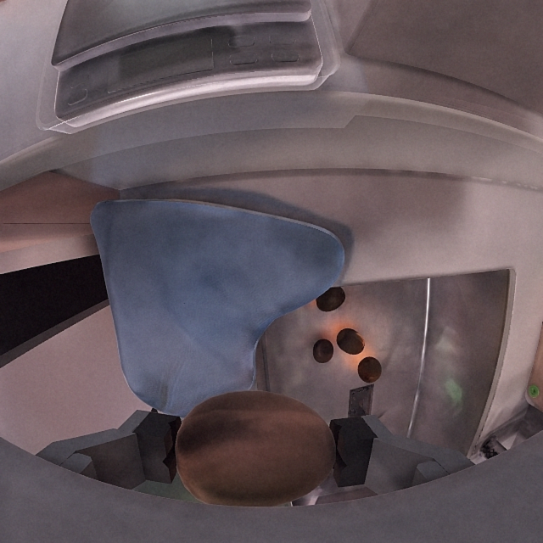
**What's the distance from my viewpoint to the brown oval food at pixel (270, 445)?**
5.7 centimeters

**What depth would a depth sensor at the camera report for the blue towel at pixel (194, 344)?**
22.8 centimeters

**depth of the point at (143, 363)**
22.1 centimeters

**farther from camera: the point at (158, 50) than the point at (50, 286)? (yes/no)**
no

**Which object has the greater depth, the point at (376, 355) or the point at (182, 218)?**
the point at (376, 355)

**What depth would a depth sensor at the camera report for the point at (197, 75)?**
7.2 centimeters

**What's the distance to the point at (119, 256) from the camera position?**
21.5 centimeters

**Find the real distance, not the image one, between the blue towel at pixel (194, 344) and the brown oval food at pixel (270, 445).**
18.5 centimeters

